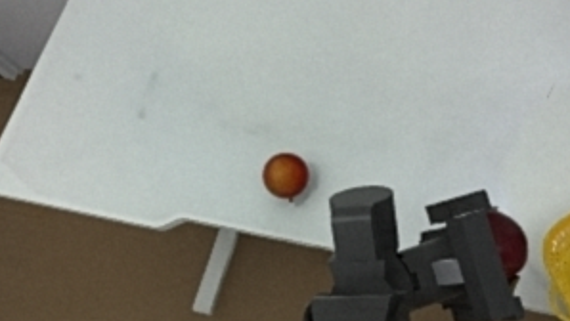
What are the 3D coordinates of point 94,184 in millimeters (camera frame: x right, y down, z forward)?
(-325, 42, 1327)

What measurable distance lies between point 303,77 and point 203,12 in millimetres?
267

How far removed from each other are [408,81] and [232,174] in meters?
0.318

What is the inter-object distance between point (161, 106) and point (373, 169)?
0.421 meters

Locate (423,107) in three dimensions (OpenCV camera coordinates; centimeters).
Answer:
(21.4, -8.0, 116.1)

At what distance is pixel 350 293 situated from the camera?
0.638 m

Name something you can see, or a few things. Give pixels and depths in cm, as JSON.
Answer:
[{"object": "orange-red fruit", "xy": [287, 167], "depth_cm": 111.9}]

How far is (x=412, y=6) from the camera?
1.255 metres

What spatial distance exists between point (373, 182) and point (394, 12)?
1.016 ft

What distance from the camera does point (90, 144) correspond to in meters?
1.371

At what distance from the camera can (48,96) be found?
4.798ft

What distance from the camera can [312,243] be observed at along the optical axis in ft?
3.693

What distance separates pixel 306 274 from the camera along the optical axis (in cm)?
196.4

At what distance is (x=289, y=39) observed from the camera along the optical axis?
1.317m

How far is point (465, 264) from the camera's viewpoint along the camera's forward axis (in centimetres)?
61.9
